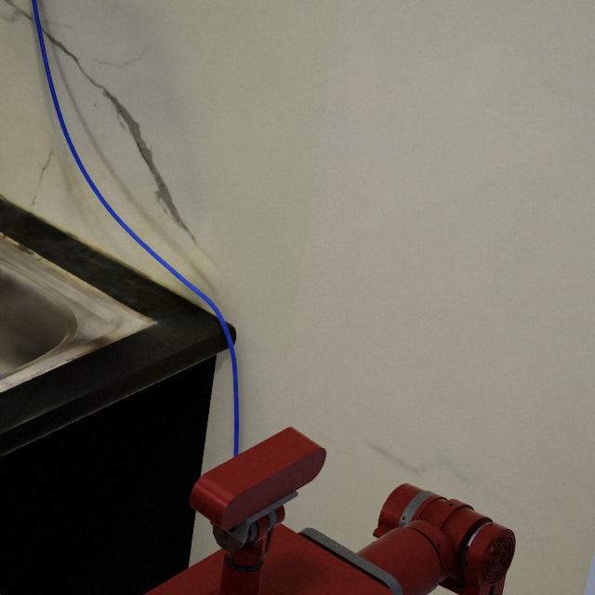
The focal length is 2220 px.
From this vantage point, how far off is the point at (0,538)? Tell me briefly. 3.82m from the camera.
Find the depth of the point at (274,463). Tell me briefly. The depth is 2.13m.
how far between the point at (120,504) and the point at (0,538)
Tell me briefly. About 0.35m.
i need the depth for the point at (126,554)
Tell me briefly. Roughly 3.60m.
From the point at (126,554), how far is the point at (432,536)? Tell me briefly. It comes to 1.21m.
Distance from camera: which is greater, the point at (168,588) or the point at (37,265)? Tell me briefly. The point at (37,265) lies farther out.
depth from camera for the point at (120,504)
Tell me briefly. Estimated at 3.57m.
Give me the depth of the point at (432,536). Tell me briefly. Estimated at 2.47m.
